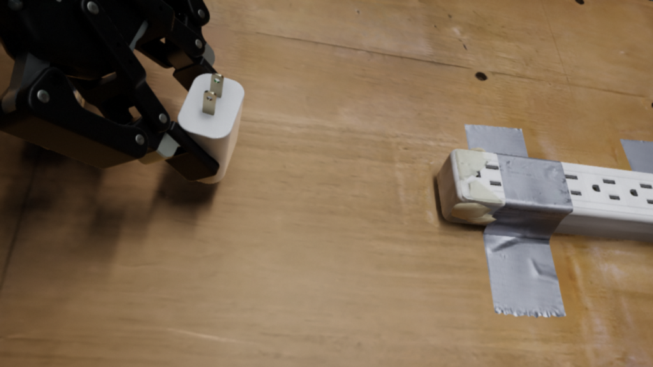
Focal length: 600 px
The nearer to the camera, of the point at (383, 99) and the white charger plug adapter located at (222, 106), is the white charger plug adapter located at (222, 106).
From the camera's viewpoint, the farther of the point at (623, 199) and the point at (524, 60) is the point at (524, 60).
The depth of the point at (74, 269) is 12.6 in.
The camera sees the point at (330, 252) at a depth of 14.2 in.
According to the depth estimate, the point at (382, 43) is 18.8 in from the camera.
